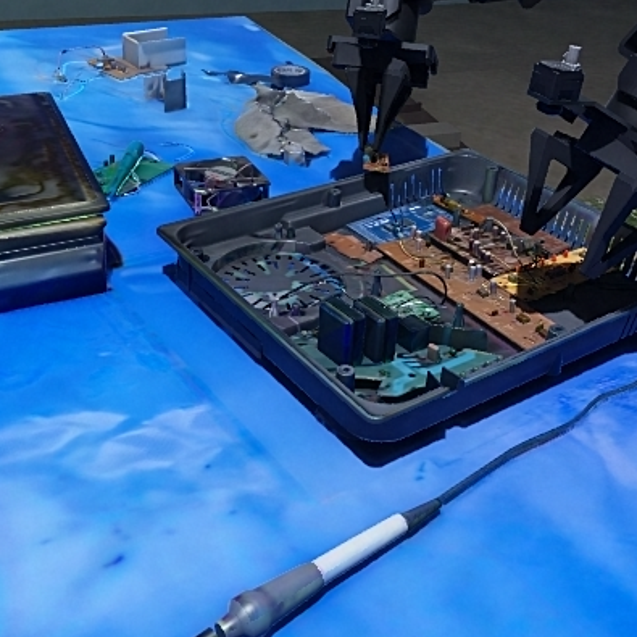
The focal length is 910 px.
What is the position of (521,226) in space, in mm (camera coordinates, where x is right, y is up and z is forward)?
(156, 71, 693)

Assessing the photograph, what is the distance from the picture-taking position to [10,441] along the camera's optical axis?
23.58 inches

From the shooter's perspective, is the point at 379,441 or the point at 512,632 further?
the point at 379,441

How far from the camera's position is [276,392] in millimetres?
653

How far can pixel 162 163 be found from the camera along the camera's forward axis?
98.6cm

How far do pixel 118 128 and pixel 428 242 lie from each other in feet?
1.522

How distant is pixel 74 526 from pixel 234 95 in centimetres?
78.9

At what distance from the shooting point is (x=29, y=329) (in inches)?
27.88

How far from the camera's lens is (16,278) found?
2.341 feet

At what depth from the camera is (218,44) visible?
142.3cm

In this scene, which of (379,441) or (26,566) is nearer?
(26,566)

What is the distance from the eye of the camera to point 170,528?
21.30 inches

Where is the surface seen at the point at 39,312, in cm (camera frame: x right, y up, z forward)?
(-22.3, 0.7, 73.0)

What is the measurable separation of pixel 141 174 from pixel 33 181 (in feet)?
0.654

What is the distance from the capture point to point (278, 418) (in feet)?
2.064

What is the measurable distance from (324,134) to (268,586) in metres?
0.712

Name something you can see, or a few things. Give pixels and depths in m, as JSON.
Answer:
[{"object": "soldering iron", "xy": [265, 603], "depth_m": 0.474}, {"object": "long brown circuit board", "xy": [516, 324], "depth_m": 0.715}]
